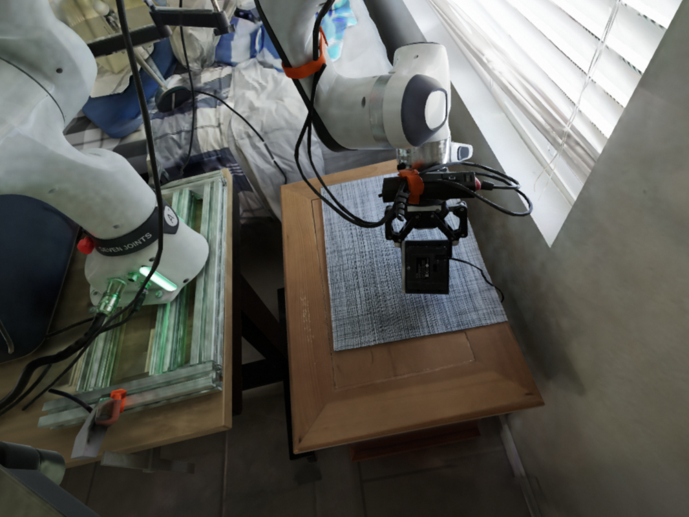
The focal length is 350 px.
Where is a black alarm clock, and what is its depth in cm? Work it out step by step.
Pixel: (423, 259)
Opposite edges: (425, 239), (425, 293)
Size in the image = 293 - 239 = 54 px
Actual size ≈ 9.8 cm
Depth = focal length · actual size / size in the image = 350 · 9.8 / 54 = 63.5 cm
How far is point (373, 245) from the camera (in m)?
0.791
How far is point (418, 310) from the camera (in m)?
0.687
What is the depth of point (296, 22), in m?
0.348
